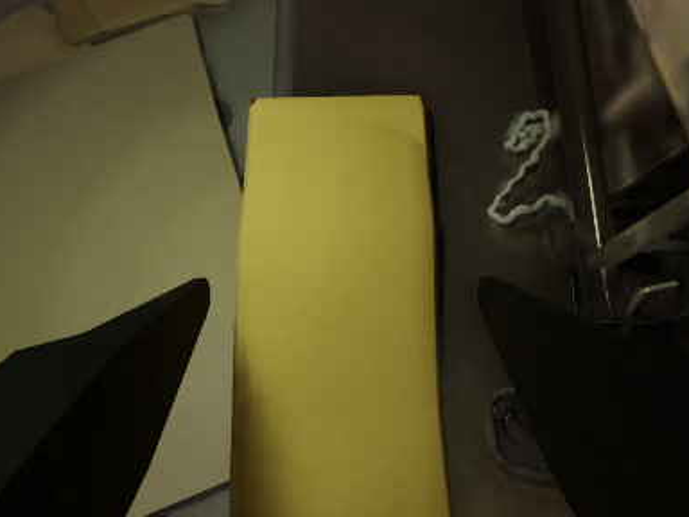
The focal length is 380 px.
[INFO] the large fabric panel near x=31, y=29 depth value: 21.9 centimeters
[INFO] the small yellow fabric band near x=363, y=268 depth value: 8.3 centimeters
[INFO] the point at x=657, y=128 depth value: 6.9 centimeters
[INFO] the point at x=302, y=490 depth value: 7.6 centimeters
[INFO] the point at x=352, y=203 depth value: 8.6 centimeters
